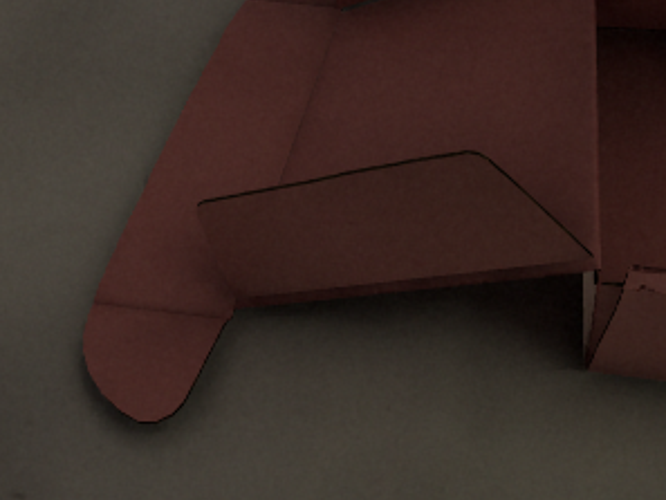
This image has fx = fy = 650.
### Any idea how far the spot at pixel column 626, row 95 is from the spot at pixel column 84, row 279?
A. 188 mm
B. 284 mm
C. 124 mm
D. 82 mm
A

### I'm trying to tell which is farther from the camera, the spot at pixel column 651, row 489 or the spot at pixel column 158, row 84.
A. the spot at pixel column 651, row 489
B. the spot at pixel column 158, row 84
B

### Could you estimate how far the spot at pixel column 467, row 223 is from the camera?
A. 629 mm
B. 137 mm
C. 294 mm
B

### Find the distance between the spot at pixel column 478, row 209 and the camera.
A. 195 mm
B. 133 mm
B

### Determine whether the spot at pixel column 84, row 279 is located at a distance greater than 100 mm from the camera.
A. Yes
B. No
A

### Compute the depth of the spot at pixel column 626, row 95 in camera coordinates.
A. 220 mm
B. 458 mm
A

